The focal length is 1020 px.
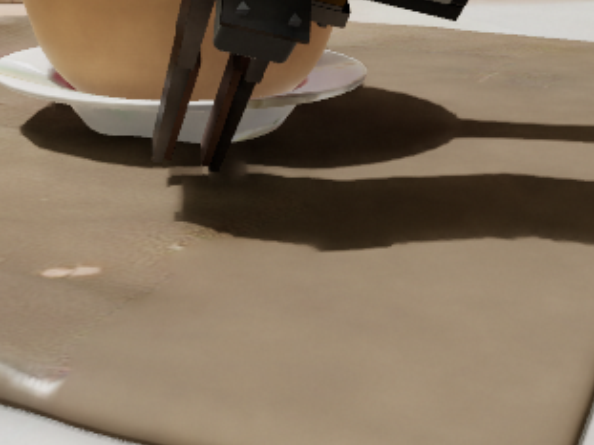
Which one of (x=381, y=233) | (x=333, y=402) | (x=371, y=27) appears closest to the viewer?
(x=333, y=402)

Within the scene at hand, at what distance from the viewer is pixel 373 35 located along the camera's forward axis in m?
0.76

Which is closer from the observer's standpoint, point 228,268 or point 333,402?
point 333,402

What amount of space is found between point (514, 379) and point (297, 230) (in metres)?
0.12

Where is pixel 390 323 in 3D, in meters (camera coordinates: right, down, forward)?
(0.025, 0.027, 0.275)

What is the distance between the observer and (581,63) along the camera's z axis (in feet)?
2.19

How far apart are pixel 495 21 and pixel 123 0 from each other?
574mm

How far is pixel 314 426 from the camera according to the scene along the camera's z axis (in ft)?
0.73

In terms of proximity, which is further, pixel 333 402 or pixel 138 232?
pixel 138 232

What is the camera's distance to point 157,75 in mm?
413

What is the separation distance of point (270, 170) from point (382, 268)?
106 millimetres

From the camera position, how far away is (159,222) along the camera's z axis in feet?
1.11

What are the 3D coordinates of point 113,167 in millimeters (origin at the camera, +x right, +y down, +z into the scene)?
(-72, -22, 411)

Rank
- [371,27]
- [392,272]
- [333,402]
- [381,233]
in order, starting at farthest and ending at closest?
[371,27]
[381,233]
[392,272]
[333,402]

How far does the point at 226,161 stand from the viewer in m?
0.41

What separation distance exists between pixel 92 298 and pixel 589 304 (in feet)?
0.46

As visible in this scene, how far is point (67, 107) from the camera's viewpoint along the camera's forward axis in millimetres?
508

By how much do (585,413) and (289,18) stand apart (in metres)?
0.14

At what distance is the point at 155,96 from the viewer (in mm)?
423

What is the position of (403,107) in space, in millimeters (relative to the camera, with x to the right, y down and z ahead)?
(56, -60, 527)

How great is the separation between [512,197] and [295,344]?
0.15 m

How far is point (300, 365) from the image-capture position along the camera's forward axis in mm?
252
